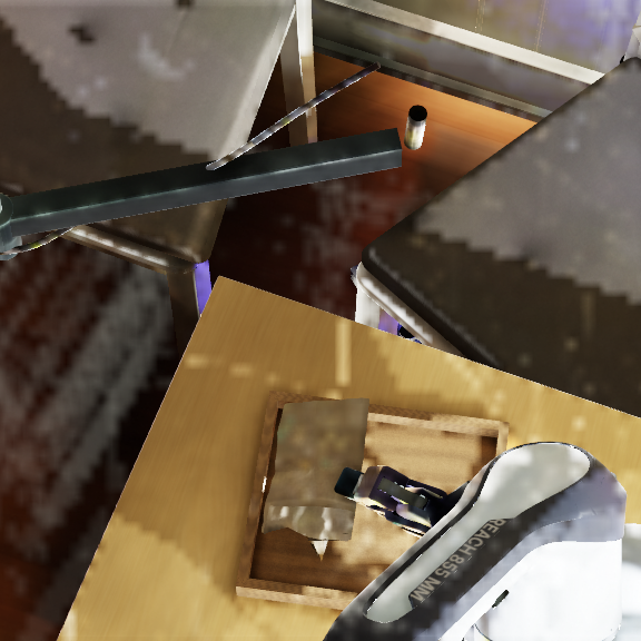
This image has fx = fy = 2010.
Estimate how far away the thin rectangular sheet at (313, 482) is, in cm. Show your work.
Real span ≈ 10.9 cm
Edge pixels: (305, 536), (327, 400)
Apparent span = √((327 - 305)² + (536 - 400)²) = 138 px
Distance from the camera = focal length · real span / apparent span = 2010 · 10.9 / 138 = 158.8 cm
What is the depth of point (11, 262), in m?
2.542
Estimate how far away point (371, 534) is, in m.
1.627
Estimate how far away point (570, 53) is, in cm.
254.6
